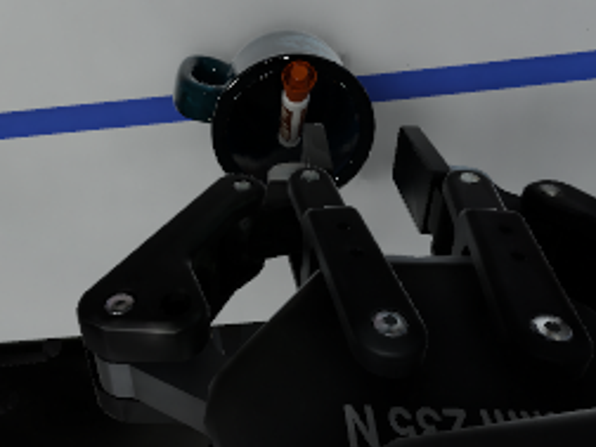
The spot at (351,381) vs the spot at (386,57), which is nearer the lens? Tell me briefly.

The spot at (351,381) is in front.

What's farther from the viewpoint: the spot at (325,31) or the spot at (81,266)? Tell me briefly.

The farther one is the spot at (81,266).

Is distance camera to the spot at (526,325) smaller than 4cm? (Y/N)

N

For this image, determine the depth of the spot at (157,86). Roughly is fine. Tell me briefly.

That's 35cm.

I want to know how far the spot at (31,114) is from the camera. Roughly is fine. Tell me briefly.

Somewhere near 36cm.

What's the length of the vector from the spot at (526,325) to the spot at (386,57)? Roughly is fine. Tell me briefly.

32cm

